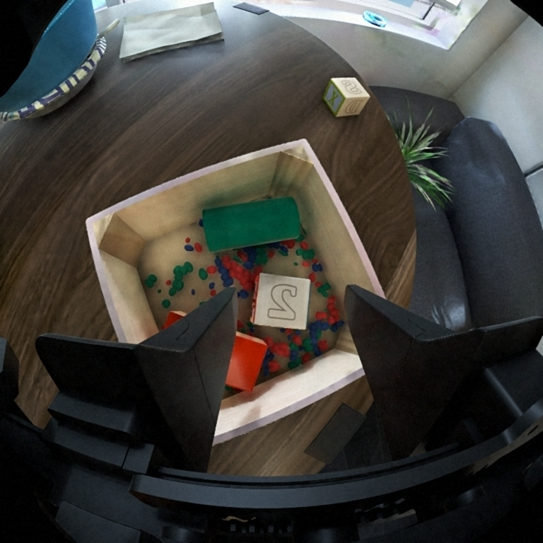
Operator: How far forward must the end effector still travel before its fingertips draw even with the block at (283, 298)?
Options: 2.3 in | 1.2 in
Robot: 1.2 in
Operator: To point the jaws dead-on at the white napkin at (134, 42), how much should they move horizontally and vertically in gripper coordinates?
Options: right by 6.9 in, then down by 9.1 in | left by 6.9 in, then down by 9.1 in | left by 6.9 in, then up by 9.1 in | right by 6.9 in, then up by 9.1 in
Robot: left by 6.9 in, then up by 9.1 in
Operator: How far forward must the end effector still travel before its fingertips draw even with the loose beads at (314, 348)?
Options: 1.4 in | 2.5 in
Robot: 1.4 in
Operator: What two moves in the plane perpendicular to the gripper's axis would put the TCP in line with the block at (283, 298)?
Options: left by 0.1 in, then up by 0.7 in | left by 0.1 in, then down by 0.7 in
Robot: left by 0.1 in, then down by 0.7 in
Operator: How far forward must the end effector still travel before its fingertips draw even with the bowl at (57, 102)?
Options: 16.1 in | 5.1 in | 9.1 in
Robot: 5.1 in
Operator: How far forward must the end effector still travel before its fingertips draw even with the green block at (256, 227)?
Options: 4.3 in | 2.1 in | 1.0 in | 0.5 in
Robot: 2.1 in
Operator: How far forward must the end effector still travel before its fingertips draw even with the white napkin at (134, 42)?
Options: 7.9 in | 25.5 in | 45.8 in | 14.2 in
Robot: 7.9 in
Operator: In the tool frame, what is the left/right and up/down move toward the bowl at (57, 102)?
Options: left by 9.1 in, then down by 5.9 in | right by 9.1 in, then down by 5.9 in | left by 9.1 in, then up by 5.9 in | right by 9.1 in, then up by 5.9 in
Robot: left by 9.1 in, then up by 5.9 in
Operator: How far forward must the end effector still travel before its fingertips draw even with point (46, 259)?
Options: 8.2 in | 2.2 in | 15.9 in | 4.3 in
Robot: 2.2 in
